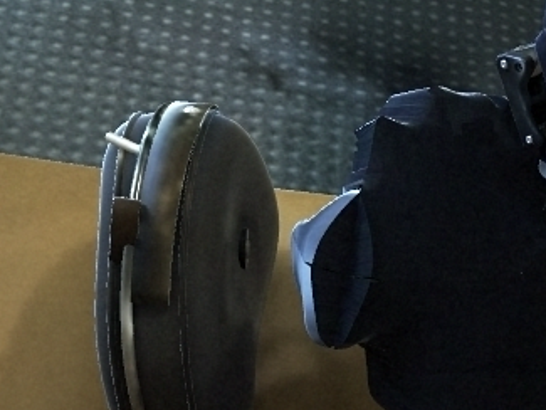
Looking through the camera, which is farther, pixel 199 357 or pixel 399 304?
pixel 199 357

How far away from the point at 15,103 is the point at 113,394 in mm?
924

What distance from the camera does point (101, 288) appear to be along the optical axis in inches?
30.62

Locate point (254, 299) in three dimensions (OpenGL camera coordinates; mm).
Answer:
(-12, -65, -882)

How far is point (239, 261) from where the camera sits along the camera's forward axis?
0.842m

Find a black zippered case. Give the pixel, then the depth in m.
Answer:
[199, 390], 0.787 m

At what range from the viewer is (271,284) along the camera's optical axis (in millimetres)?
997

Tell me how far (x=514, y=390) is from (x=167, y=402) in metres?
0.213

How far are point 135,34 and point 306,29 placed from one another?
0.800 ft

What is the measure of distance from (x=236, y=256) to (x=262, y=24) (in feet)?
3.355

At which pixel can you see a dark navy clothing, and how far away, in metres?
[442,165], 0.751 metres

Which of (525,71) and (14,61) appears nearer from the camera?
(525,71)

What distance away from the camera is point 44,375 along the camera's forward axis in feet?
2.963

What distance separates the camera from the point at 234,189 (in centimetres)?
82.4

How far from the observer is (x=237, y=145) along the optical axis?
0.842m

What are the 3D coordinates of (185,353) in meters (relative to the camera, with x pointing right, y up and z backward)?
(-0.052, -0.088, -0.772)

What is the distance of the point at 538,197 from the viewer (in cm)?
79.1

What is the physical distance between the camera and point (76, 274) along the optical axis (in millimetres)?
959
